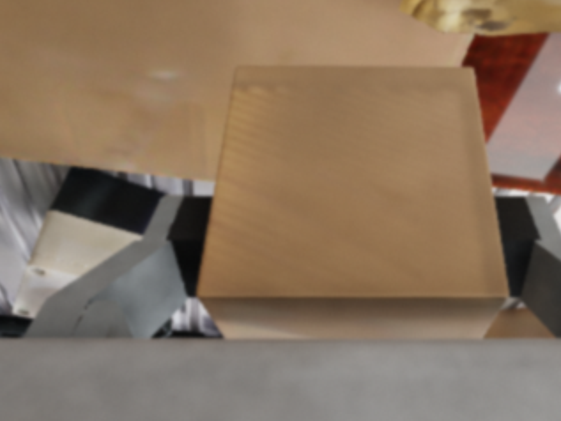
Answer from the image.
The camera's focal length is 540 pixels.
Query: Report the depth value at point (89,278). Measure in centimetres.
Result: 10.9 cm.
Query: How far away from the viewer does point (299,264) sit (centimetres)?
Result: Close to 10.5 cm.
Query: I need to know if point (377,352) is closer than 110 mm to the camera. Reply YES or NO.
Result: YES
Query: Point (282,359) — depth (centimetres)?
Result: The camera is 8.0 cm from point (282,359).
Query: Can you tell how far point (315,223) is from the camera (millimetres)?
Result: 109 mm or so.
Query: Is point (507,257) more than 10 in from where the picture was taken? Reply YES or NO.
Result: NO
